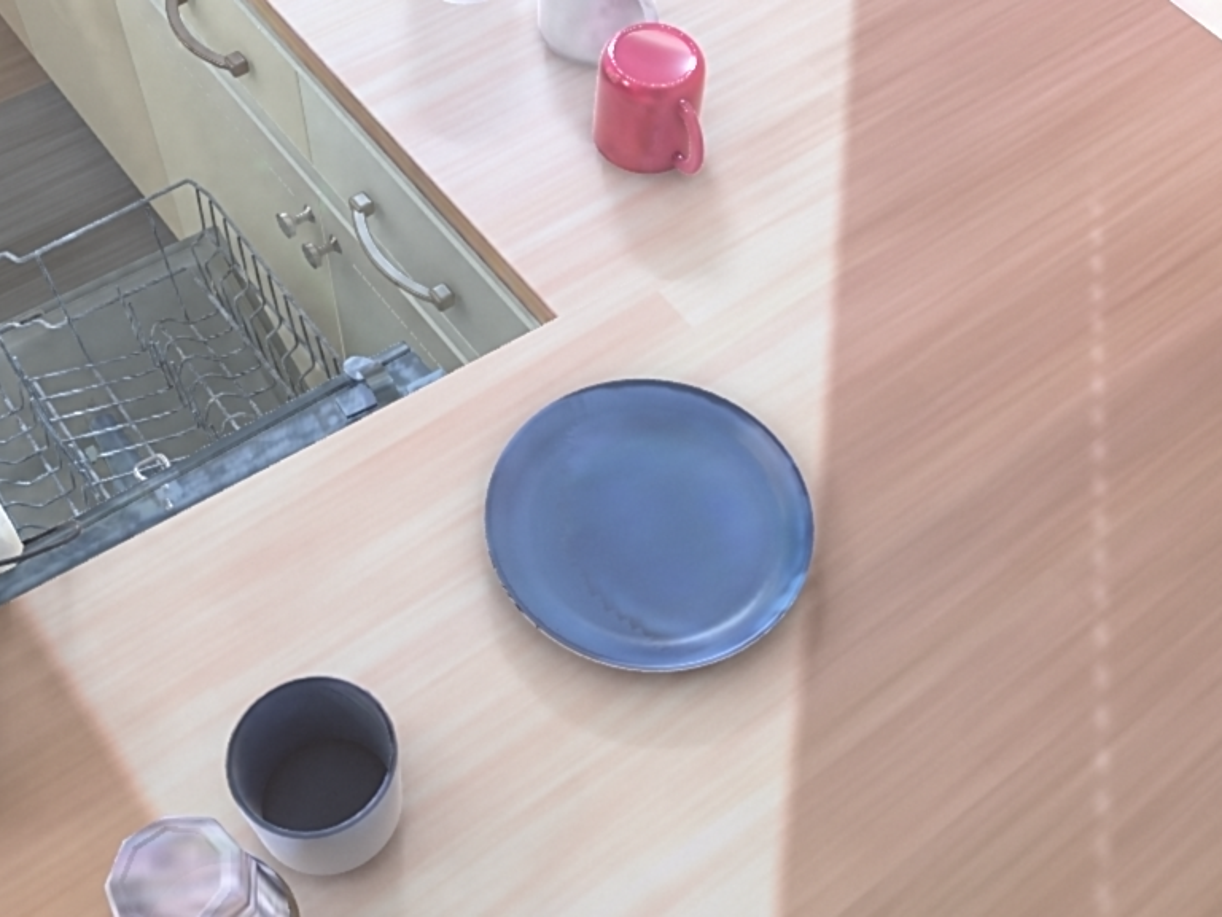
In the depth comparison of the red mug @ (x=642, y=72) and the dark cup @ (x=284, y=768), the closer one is the dark cup.
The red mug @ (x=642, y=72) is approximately 8 cm in width.
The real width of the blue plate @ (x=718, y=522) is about 21 cm.
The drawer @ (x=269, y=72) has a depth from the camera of 130 cm.
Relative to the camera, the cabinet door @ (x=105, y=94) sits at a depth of 192 cm.
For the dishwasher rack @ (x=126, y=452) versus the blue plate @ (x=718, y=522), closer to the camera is the blue plate.
